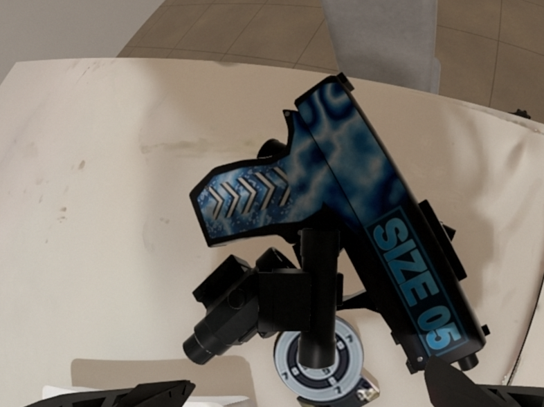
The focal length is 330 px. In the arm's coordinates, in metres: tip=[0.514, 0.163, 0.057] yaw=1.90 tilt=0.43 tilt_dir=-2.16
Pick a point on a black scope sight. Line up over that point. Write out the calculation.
Black scope sight: at (234, 301)
Going straight down, the gripper lands at: (335, 363)
Error right in the image ≈ -0.046 m
Error up in the image ≈ 0.030 m
Image right, in the arm's axes = (cos(yaw), sin(yaw)) = (cos(1.90), sin(1.90)) = (-0.323, 0.946)
Image up, in the arm's axes = (-sin(yaw), cos(yaw)) = (-0.946, -0.323)
Move = error right × image right + error up × image up = -0.046 × (-0.323, 0.946) + 0.030 × (-0.946, -0.323) = (-0.014, -0.053) m
Target = tip + move = (0.514, 0.163) + (-0.014, -0.053) = (0.500, 0.110) m
Distance to move = √((-0.014)² + (-0.053)²) = 0.055 m
Already lined up (within 0.02 m)? 0.055 ≥ 0.02, so no
